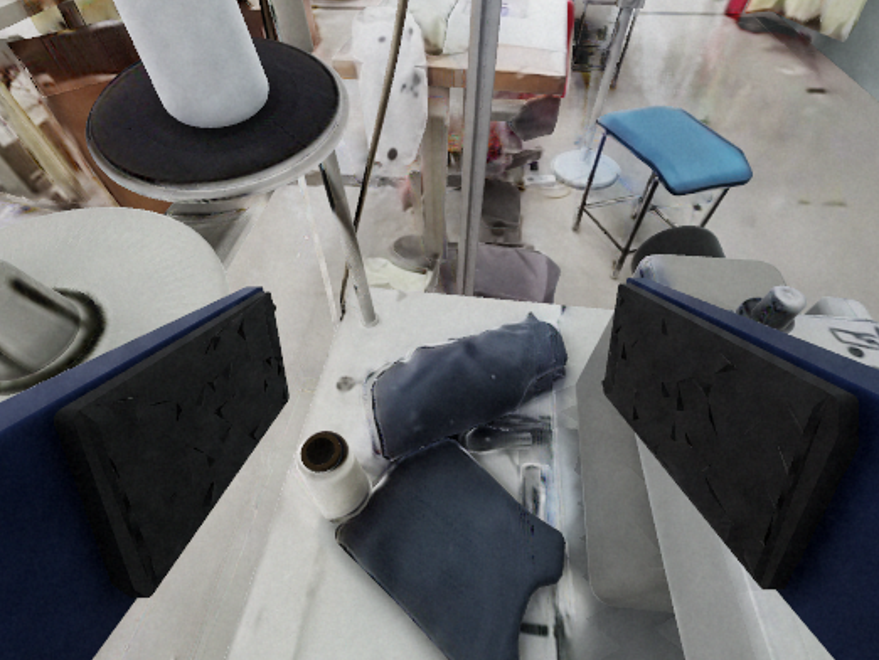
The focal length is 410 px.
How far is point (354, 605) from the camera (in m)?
0.333
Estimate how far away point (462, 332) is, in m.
0.496
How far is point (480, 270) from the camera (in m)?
1.304
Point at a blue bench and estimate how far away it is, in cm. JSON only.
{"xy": [677, 145], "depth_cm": 139.4}
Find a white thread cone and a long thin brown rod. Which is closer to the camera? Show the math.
White thread cone: pixel (199, 36), depth ≈ 16.0 cm
Long thin brown rod: pixel (399, 19), depth ≈ 25.4 cm
Comparison: 16.0 < 25.4
Answer: white thread cone
